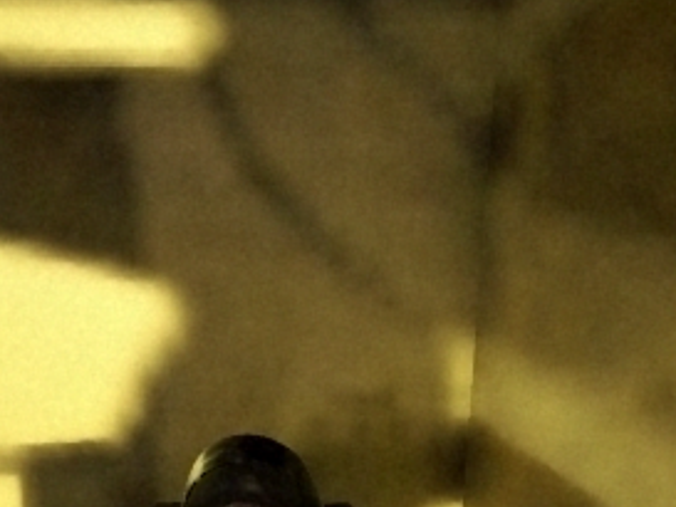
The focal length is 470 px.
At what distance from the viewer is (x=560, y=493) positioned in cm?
10.7

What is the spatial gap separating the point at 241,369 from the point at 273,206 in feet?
0.157

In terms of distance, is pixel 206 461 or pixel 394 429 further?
pixel 394 429

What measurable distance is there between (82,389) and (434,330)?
0.105 metres

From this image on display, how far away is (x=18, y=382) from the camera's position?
11.7 cm

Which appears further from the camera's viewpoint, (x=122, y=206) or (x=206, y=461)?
(x=122, y=206)

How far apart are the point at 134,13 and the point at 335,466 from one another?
0.136 m

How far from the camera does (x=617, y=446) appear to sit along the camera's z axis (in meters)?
0.093

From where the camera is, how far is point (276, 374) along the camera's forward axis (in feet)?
0.437

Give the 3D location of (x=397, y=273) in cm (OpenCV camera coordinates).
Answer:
(1.6, 0.7, 14.0)

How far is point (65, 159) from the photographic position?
0.386 feet

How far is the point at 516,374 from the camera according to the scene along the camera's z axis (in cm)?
12.6

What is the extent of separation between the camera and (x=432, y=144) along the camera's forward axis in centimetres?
14.0

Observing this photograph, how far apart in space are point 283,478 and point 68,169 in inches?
3.69

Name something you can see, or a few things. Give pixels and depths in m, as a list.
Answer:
- car key fob (263, 500): 0.089 m

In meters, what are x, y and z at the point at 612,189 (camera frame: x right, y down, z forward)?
(0.053, -0.011, 0.100)

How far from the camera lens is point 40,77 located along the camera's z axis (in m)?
0.116
